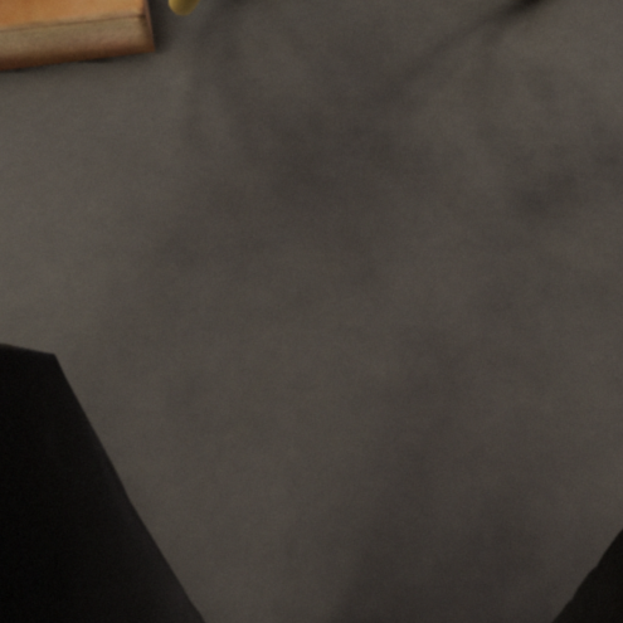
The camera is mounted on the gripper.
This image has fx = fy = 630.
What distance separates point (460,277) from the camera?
14.3 cm
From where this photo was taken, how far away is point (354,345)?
13.4 cm
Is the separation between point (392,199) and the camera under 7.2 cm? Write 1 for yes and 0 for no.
0
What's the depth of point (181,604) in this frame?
4.9 cm
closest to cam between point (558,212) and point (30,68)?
point (558,212)
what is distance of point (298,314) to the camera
14.0 cm
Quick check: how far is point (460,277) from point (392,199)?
2.9 cm
